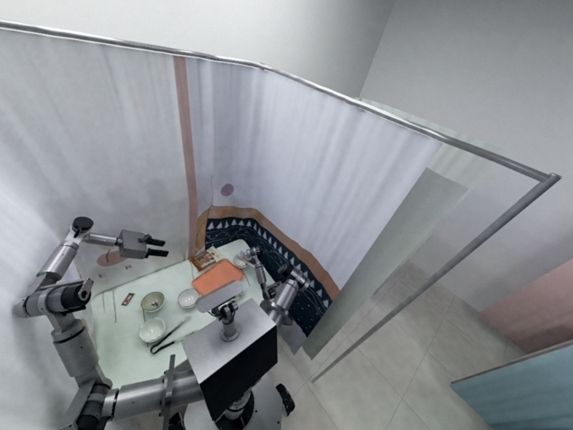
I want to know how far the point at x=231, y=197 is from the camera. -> 1401 millimetres
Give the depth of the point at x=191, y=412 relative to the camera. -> 1203 millimetres
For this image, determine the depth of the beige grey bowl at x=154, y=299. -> 1233 millimetres
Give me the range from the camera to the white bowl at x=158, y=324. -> 1134 millimetres
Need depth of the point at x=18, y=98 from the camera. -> 623 millimetres
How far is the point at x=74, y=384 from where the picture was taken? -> 698 millimetres
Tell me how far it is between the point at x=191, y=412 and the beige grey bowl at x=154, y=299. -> 708 millimetres
